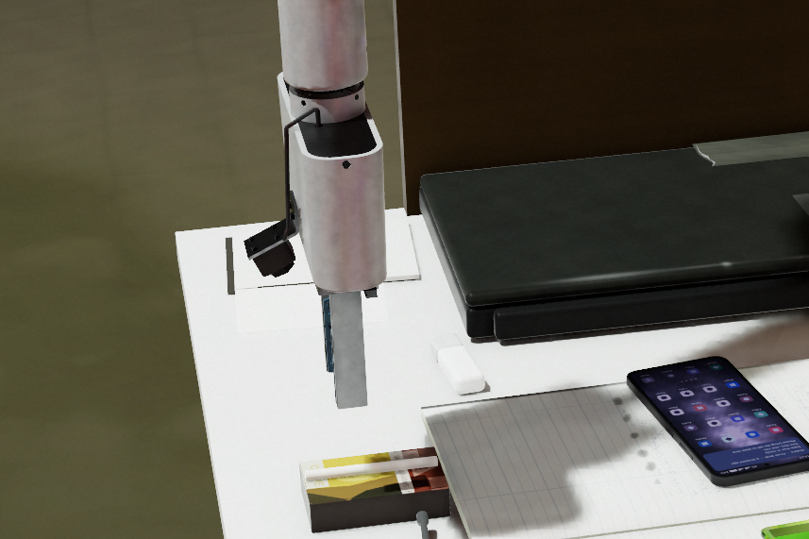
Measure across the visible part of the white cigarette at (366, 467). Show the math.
True size ~ 8.8 cm
Opposite edges: (305, 475), (437, 460)
Size in the image = sqrt((437 - 305)**2 + (475 - 460)**2) = 133 px
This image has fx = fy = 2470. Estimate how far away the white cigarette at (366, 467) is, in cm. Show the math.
Distance from the camera = focal length * true size / size in the image = 2470 * 8.8 / 133 = 163.4 cm
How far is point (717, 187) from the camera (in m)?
1.975
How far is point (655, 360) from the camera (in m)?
1.802
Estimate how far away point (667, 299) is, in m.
1.834
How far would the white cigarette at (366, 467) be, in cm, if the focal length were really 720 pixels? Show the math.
Distance from the camera = focal length * true size / size in the image = 720 * 8.8 / 133 = 47.6 cm
